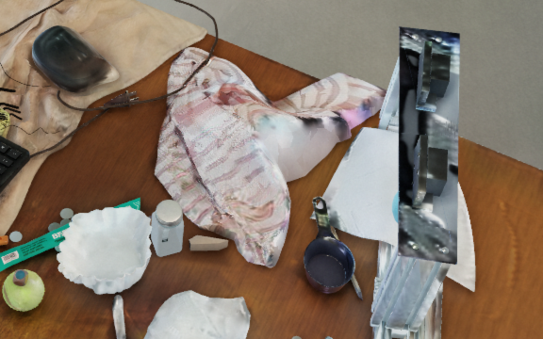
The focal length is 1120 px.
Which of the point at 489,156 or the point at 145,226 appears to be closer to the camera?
the point at 145,226

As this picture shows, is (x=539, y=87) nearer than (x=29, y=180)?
No

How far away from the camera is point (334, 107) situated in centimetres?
201.3

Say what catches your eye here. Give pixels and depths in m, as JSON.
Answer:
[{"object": "green packaging", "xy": [41, 242], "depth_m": 1.810}, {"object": "striped cloth", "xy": [264, 140], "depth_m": 1.887}, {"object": "small dark container", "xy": [336, 267], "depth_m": 1.861}, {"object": "crumpled white sheet", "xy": [201, 332], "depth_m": 1.756}]

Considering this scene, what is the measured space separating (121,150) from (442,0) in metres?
1.63

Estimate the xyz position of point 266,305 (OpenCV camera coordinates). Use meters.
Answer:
(-0.008, 0.220, 1.811)

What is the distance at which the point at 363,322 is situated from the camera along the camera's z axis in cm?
181.4

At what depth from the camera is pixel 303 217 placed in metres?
1.91

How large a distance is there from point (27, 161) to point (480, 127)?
153.5cm

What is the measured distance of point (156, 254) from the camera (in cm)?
184.0

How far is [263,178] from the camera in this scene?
6.186ft

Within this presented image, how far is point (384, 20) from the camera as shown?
323.7 cm

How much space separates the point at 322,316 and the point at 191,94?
468 mm

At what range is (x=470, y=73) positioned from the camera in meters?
3.16

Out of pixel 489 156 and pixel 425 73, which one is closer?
pixel 425 73

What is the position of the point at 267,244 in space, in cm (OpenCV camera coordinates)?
(-0.7, 12.3, 184.8)

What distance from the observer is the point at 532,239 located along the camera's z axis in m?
1.94

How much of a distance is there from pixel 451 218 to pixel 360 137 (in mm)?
392
